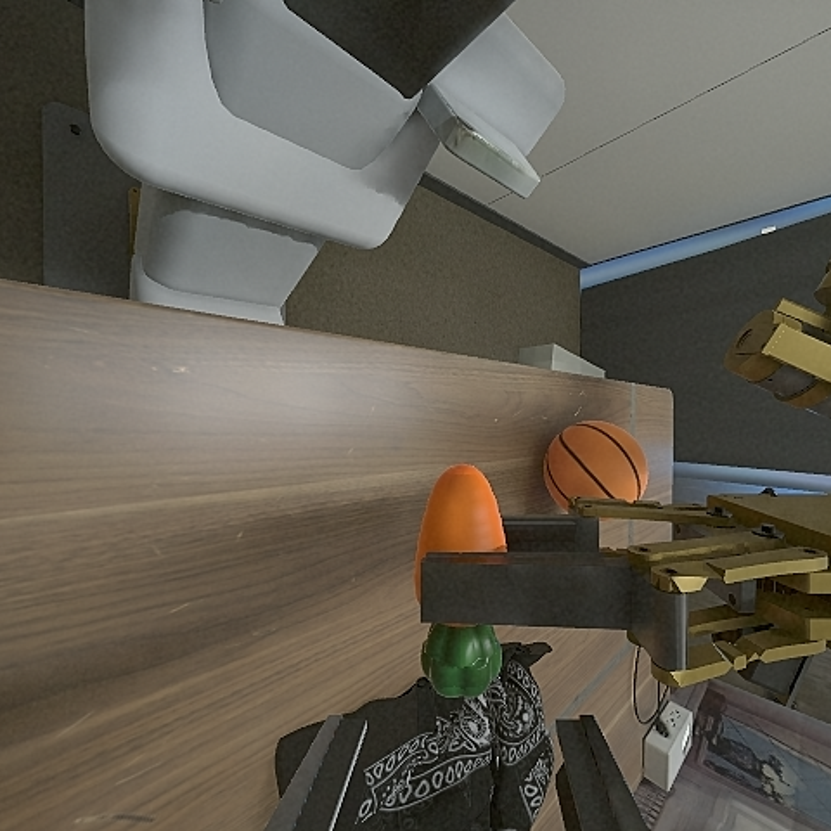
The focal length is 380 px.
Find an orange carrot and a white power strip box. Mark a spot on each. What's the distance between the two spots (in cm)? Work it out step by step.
Orange carrot: pixel (459, 490), depth ≈ 15.2 cm
White power strip box: pixel (662, 767), depth ≈ 69.1 cm
Offset in the image plane ≈ 69.9 cm
Depth offset = 69.1 - 15.2 = 53.9 cm
Straight-line distance = √(offset in the image plane² + depth offset²) = √(69.9² + 53.9²) = 88.3 cm
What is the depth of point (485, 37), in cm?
37.6
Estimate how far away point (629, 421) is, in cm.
66.6
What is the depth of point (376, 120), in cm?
39.7
